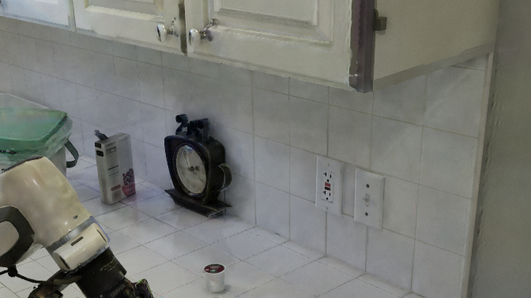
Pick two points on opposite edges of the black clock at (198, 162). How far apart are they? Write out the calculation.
True size ≈ 23.7 cm
Edge pixels: (198, 119), (198, 213)
Size in the image = 213 − 119 = 94 px
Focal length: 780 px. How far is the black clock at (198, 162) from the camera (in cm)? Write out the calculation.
Depth = focal length × true size ÷ size in the image = 780 × 23.7 ÷ 94 = 196.7 cm
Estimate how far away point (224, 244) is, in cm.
177.6
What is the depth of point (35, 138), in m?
1.898
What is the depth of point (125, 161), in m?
2.040
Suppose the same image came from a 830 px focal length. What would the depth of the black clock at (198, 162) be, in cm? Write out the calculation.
Depth = focal length × true size ÷ size in the image = 830 × 23.7 ÷ 94 = 209.3 cm
